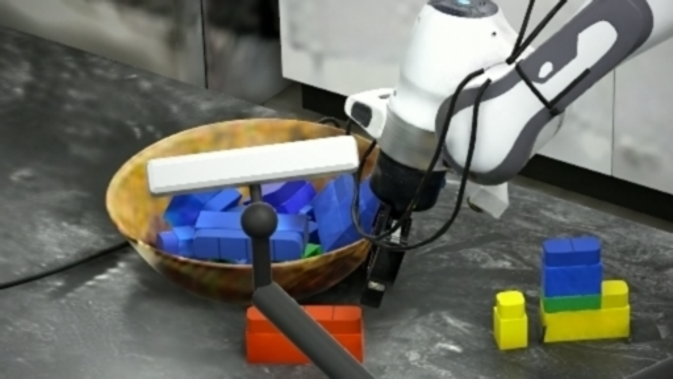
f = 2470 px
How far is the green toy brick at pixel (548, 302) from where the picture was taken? 2.70 metres
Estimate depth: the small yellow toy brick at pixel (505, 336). 2.70 metres
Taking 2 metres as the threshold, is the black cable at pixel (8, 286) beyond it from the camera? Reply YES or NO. YES
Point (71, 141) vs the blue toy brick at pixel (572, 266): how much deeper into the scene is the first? 0.49 metres
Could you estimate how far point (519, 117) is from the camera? 2.38 metres
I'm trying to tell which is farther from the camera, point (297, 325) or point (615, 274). point (615, 274)
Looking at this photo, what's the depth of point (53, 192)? 3.05 metres
